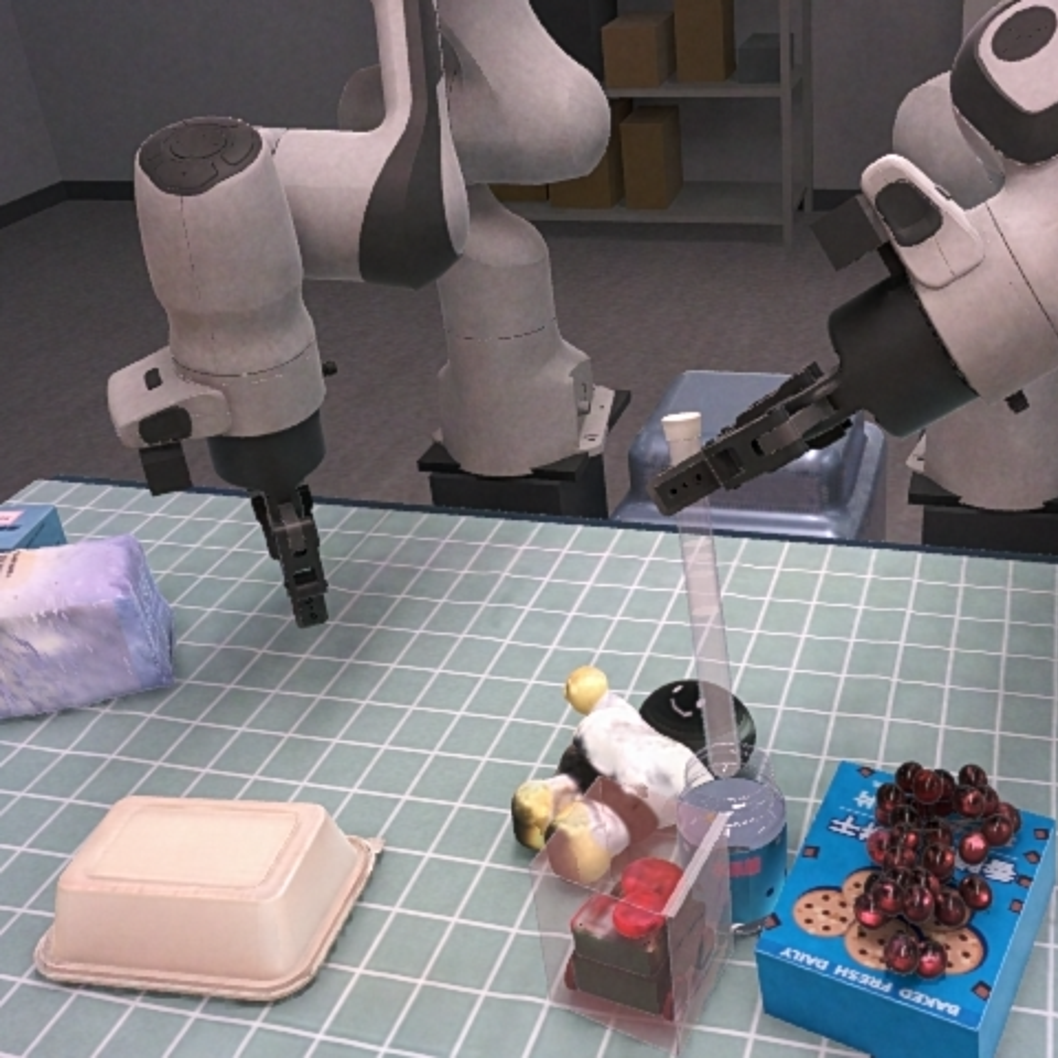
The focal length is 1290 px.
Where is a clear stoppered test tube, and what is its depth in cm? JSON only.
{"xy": [697, 547], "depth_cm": 69.3}
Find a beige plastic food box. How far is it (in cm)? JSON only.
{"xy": [287, 889], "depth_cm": 74.0}
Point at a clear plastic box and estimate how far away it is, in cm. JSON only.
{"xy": [629, 913], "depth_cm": 65.1}
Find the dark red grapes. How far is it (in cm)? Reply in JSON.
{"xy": [973, 794], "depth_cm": 72.6}
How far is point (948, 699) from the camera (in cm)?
94.7
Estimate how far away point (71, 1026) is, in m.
0.727
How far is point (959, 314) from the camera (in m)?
0.594
